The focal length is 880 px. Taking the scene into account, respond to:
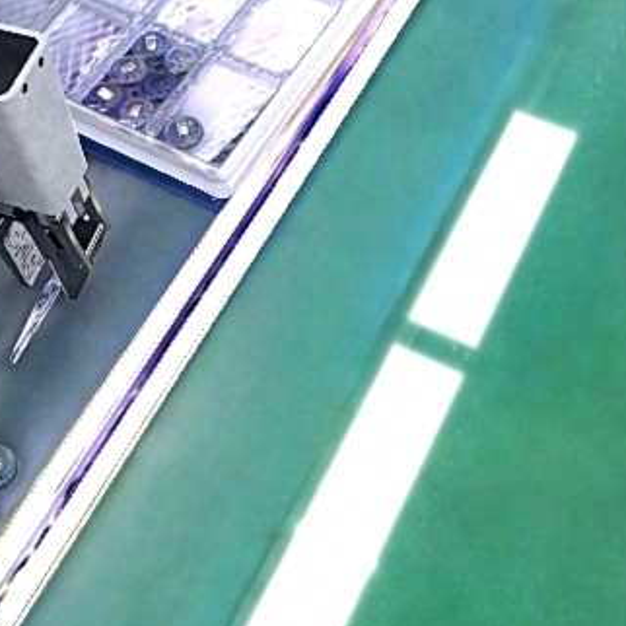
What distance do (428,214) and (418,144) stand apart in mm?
63

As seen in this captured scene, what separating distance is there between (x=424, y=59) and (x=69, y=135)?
33.9 cm

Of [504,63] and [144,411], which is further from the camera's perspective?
[504,63]

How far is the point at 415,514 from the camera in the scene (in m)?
0.524

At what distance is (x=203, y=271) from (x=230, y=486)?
0.152 metres

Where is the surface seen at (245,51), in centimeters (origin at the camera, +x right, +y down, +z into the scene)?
(-5.1, -20.0, 67.6)

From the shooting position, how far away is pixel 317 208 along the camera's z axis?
62.9 cm

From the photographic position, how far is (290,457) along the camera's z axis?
542 mm

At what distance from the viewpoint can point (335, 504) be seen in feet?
1.731

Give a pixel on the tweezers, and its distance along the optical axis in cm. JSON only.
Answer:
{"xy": [47, 290], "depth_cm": 59.1}

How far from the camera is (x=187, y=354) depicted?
1.878 feet

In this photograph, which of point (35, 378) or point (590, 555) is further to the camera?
point (35, 378)

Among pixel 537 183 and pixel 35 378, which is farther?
pixel 537 183

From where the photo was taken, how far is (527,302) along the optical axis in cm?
59.2

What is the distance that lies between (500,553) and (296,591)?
0.120 m

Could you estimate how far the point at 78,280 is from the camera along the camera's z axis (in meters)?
0.582

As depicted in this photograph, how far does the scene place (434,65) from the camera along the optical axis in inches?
27.29

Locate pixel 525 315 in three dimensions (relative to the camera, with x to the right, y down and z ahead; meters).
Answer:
(0.141, 0.002, 0.587)
